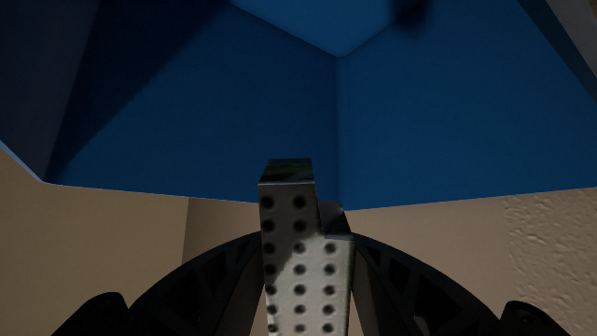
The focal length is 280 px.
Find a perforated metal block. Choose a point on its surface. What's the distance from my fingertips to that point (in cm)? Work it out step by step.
Where the fingertips would meet: pixel (307, 252), depth ≈ 12.0 cm
Perforated metal block: pixel (298, 291), depth ≈ 9.7 cm
Ahead = object depth - fingertip depth = 9.7 - 12.0 = -2.3 cm
Right of the fingertips ≈ -0.4 cm
Down from the fingertips ≈ 0.7 cm
Straight-line distance = √(ahead² + right² + down²) = √((-2.3)² + (-0.4)² + 0.7²) = 2.4 cm
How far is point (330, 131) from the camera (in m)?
0.439
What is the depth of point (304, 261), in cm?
9.3
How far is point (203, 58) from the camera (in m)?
0.334
